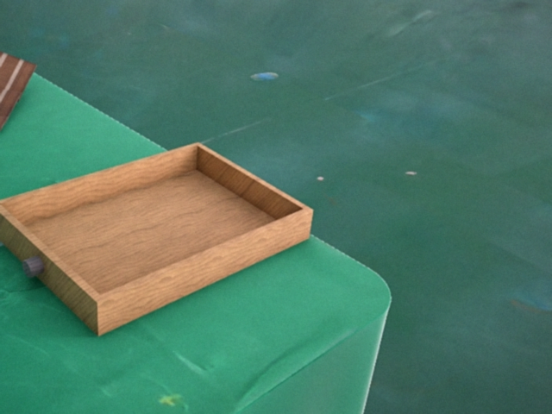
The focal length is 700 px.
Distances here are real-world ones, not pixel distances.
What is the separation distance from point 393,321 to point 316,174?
78.5cm

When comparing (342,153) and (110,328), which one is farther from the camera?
(342,153)

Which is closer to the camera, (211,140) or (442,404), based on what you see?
(442,404)

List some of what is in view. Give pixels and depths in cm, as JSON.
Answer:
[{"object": "box", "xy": [175, 231], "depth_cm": 78.7}]

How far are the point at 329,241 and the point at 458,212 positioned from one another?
506 millimetres

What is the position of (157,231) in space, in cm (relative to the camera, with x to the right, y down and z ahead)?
(-13.3, 2.8, 78.3)

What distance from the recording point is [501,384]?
63.37 inches

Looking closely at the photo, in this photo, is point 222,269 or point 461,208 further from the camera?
point 461,208

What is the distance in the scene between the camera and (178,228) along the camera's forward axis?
31.18 inches

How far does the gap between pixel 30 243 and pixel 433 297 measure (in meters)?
1.380

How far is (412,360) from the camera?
164.9cm

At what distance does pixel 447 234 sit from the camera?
2168 mm

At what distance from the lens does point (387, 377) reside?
1590mm

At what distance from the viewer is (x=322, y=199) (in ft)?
7.457

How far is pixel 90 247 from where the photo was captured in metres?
0.742

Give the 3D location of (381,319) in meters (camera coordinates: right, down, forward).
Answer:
(0.108, 0.115, 0.710)

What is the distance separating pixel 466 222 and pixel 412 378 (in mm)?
788

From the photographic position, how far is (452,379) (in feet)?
5.273
